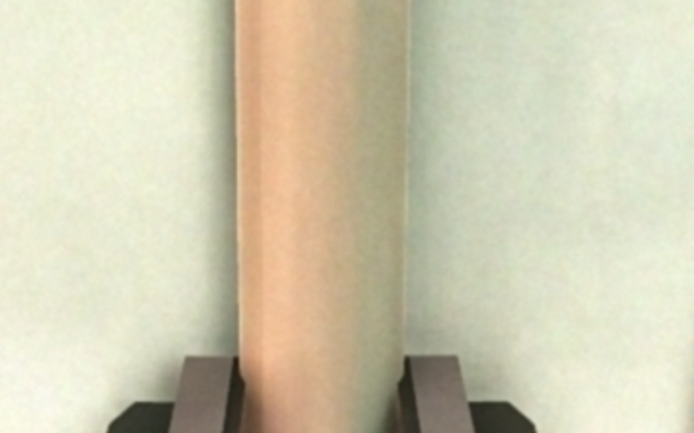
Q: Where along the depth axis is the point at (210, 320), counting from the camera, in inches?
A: 7.3 in
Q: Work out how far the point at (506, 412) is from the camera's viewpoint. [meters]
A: 0.176 m
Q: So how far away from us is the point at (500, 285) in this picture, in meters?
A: 0.185 m
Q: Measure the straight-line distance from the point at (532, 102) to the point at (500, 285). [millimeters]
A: 20 mm
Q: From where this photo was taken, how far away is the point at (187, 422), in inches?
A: 6.5 in
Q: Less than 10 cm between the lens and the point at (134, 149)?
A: no
